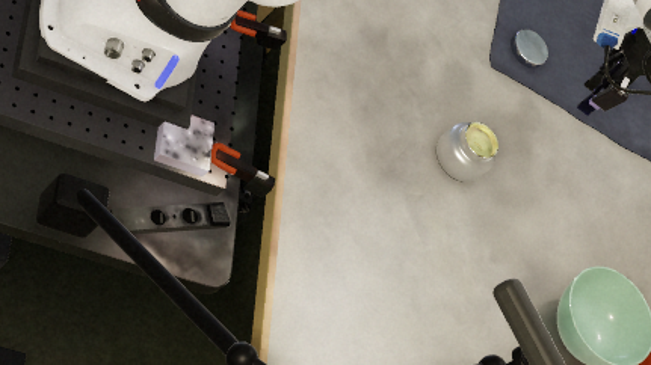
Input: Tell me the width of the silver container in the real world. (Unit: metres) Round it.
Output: roughly 0.1m
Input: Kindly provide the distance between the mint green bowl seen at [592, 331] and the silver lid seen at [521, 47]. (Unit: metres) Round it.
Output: Roughly 0.5m in a straight line.
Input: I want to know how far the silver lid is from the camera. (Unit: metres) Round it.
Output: Somewhere near 2.6m.
